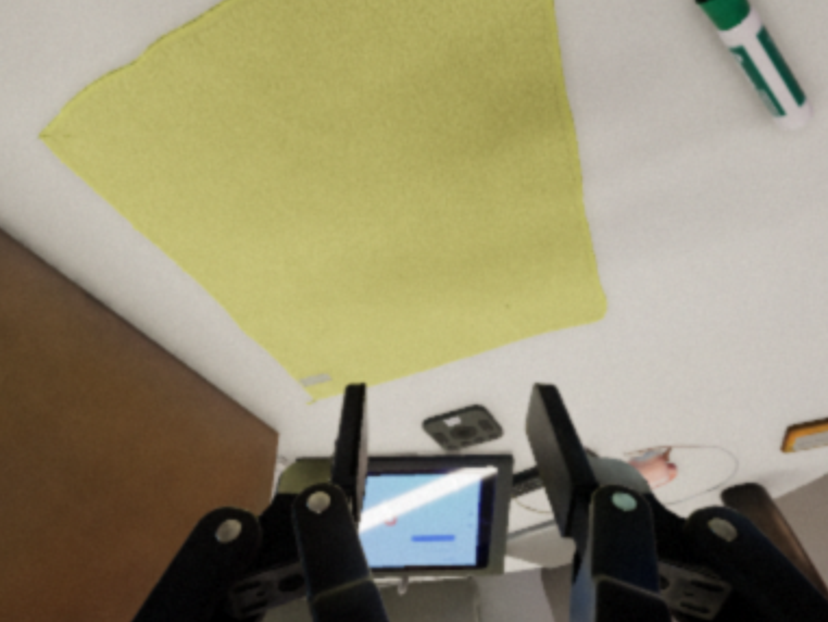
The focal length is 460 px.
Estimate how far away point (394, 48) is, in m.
0.265
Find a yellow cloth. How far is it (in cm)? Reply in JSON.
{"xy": [400, 105], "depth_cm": 28.8}
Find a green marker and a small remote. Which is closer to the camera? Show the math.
Green marker: pixel (753, 55), depth ≈ 25.8 cm
Small remote: pixel (450, 433), depth ≈ 58.0 cm
Comparison: 25.8 < 58.0
Answer: green marker
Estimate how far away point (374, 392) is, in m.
0.528
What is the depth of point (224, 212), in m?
0.342
